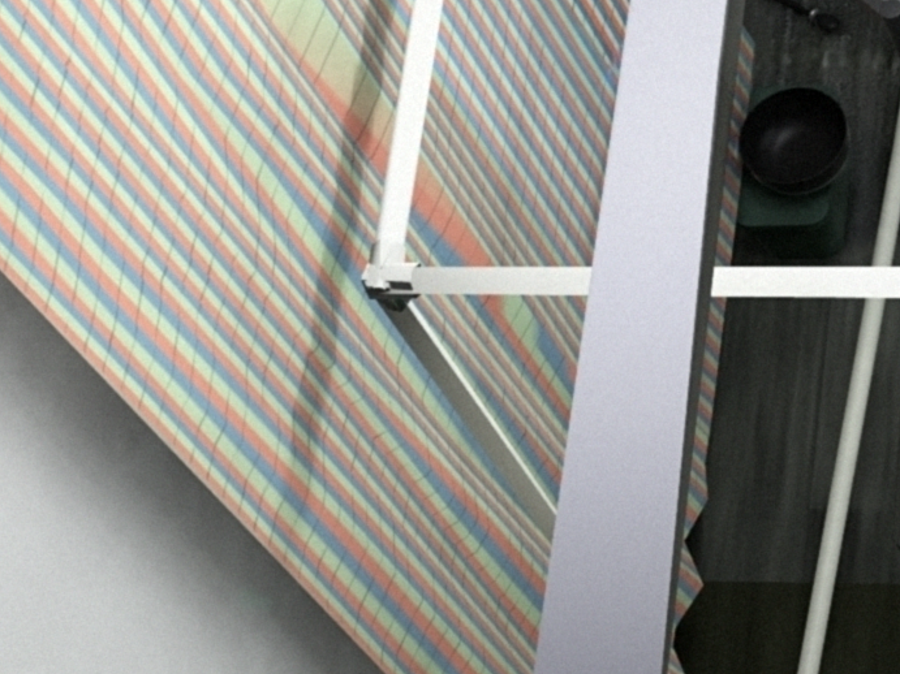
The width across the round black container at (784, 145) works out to 0.2 meters.
